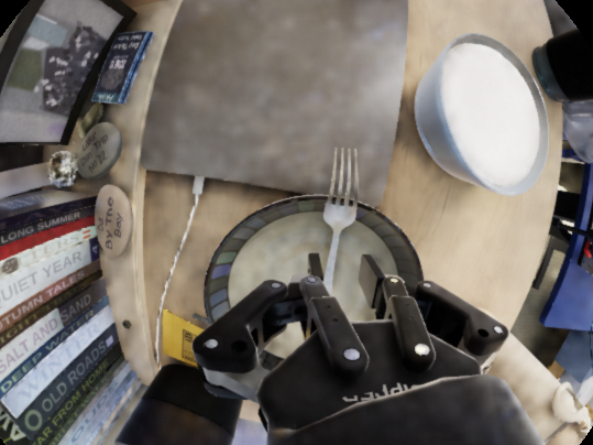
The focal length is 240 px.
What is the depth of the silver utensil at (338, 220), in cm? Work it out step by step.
Physical span ≈ 2.2 cm
Endpoints: (323, 218), (350, 223)
Apparent span = sqrt((350 - 323)^2 + (223 - 218)^2) = 27 px
Depth = focal length * physical span / apparent span = 240 * 2.2 / 27 = 19.6 cm
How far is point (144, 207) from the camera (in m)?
0.248
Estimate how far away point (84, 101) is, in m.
0.197
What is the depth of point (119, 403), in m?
0.244
